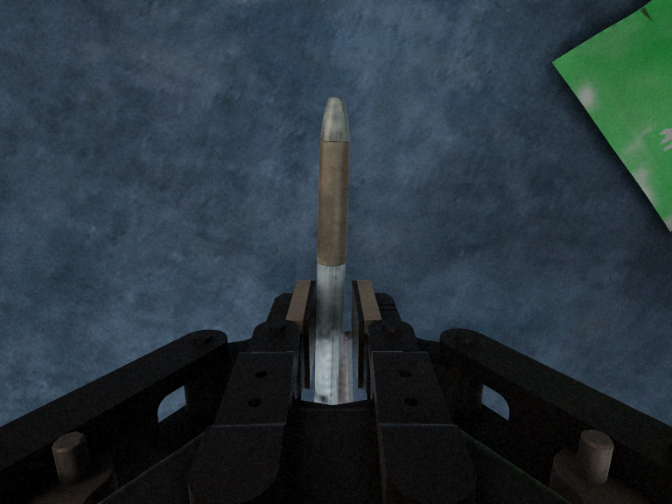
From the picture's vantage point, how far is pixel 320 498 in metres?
0.06

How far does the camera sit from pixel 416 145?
0.18 meters

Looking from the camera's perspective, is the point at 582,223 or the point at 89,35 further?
the point at 582,223

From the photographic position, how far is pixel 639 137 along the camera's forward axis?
0.572 feet

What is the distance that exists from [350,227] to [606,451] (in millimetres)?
130

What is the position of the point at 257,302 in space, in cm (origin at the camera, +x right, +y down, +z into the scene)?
(-3.6, 2.3, 19.9)

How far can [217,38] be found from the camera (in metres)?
0.17

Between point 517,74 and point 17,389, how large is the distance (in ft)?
0.88

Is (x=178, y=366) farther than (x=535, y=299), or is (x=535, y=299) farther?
(x=535, y=299)

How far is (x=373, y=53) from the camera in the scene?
169 millimetres

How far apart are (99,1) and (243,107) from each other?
0.212ft

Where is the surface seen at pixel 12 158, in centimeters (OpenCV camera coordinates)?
(-13.5, -3.9, 18.0)

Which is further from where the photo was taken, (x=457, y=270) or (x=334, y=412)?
(x=457, y=270)

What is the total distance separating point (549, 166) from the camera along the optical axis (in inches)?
7.15

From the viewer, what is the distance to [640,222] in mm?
188

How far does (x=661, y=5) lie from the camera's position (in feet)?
0.53

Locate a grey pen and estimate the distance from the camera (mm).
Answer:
[329, 255], 148 mm

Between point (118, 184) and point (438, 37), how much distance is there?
0.14m
